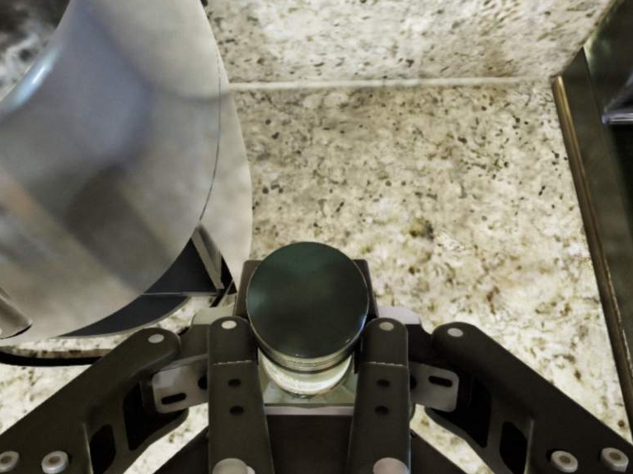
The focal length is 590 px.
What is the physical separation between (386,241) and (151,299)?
0.200 metres

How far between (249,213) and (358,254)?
10.2cm

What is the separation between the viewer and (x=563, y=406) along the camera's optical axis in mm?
130

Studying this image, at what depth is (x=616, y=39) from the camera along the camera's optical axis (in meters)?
0.459

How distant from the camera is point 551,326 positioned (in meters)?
0.480

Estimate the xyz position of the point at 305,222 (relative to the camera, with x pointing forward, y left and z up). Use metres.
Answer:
(0.504, 0.010, 0.012)

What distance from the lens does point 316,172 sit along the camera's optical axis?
52.2 cm

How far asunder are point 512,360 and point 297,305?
5.4 cm

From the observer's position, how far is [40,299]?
25.5cm

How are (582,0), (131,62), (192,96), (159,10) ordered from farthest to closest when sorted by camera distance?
(582,0) → (192,96) → (159,10) → (131,62)

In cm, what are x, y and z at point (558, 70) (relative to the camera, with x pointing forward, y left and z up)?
(56.1, -23.0, 15.9)

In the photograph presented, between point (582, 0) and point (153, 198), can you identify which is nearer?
point (153, 198)

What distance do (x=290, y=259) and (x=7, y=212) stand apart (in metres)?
0.118

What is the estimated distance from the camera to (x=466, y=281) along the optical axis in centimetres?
49.1

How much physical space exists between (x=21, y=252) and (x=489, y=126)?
43.6 centimetres

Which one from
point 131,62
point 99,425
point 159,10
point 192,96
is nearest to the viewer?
point 99,425

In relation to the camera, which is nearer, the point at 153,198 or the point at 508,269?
the point at 153,198

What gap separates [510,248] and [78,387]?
1.411ft

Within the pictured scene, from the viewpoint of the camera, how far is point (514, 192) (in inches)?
20.55

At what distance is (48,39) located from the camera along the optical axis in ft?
0.625

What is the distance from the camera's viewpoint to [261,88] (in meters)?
0.551

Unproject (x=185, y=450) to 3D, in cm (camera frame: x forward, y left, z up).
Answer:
(12.2, 2.8, -4.5)
